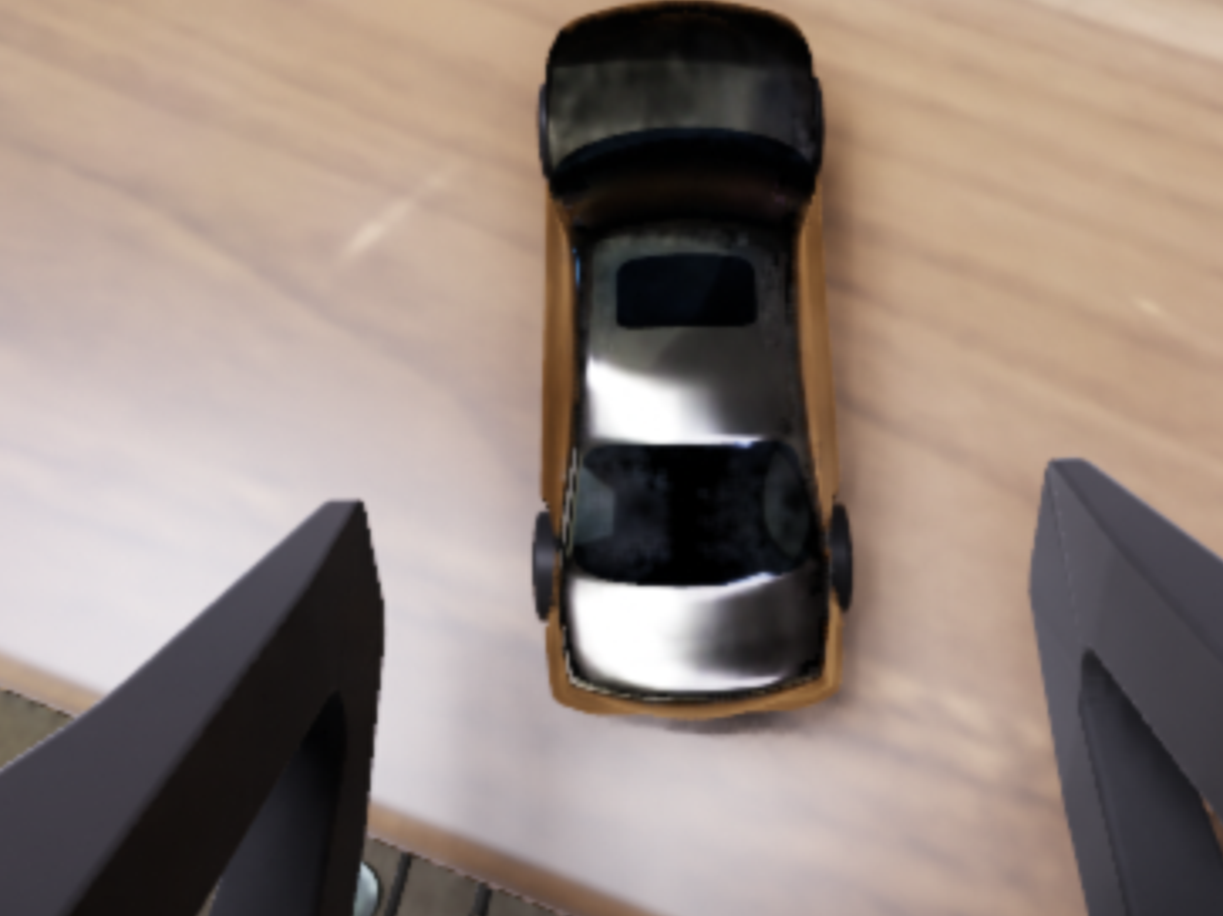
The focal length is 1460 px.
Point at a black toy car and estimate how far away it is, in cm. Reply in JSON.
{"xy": [719, 324], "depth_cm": 13.0}
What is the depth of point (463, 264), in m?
0.156
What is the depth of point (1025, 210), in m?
0.158
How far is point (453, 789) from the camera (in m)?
0.137
